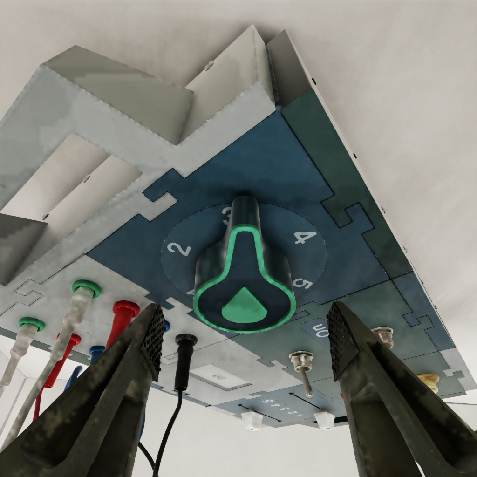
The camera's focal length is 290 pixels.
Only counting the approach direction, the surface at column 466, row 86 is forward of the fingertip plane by 106 millimeters.
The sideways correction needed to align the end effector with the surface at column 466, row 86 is 122 millimeters to the right.
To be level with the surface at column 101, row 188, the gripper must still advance 46 millimeters.
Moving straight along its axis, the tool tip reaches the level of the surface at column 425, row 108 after 107 millimeters.
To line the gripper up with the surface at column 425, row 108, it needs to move 106 millimeters to the right.
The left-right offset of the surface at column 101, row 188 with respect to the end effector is 66 millimeters to the left.
